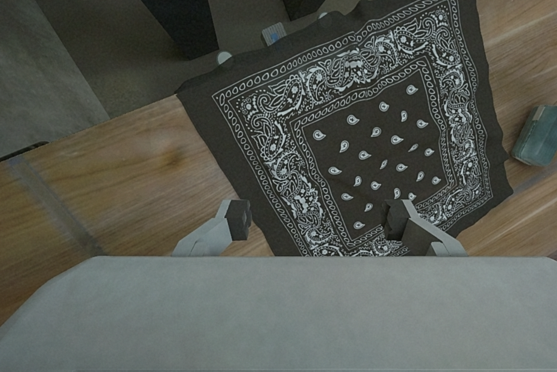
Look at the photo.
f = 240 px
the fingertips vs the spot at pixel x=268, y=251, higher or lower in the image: higher
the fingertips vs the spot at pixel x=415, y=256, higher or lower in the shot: higher
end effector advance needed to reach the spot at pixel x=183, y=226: 17.0 cm
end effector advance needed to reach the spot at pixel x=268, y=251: 18.2 cm
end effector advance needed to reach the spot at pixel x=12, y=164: 16.1 cm
